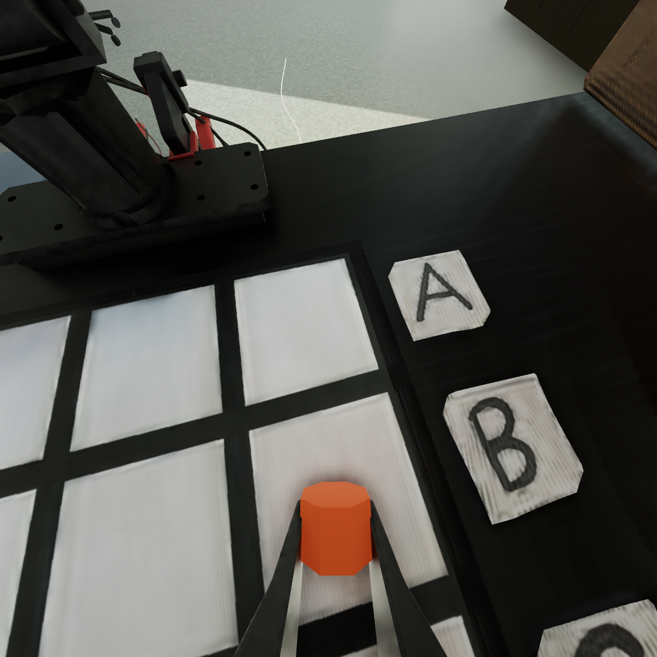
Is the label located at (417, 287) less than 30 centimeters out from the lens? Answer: Yes
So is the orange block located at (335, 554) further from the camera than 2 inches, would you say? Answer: Yes
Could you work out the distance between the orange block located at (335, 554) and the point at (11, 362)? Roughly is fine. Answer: Estimated: 23 centimeters.
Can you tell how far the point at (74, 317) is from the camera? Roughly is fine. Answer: I'd estimate 15 centimeters.
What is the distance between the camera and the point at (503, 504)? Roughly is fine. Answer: Approximately 11 centimeters.
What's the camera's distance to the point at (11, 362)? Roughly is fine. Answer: Close to 14 centimeters.
